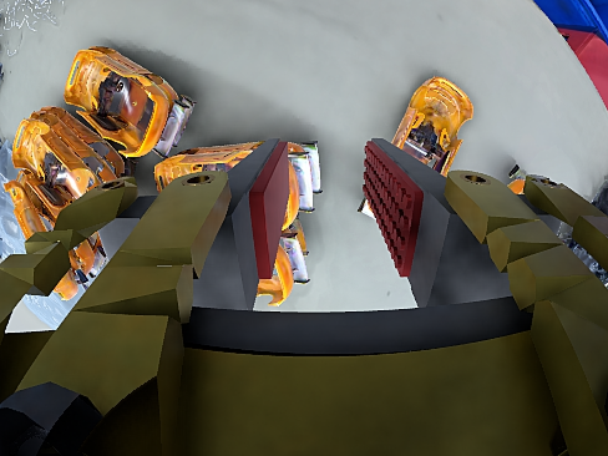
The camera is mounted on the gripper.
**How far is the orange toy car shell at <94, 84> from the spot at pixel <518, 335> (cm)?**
approx 29.5 centimeters

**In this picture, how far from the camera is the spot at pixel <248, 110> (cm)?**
22.2 centimeters.

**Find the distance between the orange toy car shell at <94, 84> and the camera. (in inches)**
Its depth is about 7.2 inches.

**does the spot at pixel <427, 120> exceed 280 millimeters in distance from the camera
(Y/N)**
N

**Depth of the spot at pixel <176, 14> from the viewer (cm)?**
Somewhere near 17.9 centimeters.

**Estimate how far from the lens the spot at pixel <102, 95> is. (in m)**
About 0.170 meters from the camera.

